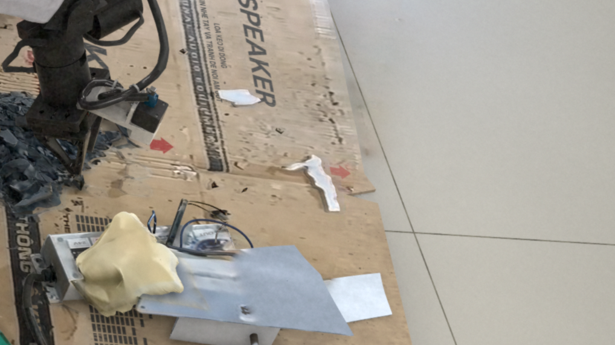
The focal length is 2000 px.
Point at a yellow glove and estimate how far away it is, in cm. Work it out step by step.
Position in the image: (125, 242)
Edge pixels: (93, 307), (159, 243)
Apparent span = √((159 − 93)² + (307 − 243)²) = 92 px
Physical span ≈ 10.0 cm
Distance from the camera = focal length × physical span / apparent span = 2000 × 10.0 / 92 = 217.4 cm
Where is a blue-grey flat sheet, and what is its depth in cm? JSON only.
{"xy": [229, 291], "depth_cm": 219.2}
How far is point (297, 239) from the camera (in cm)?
237.4
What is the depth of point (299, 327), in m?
2.206
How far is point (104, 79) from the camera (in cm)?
219.4
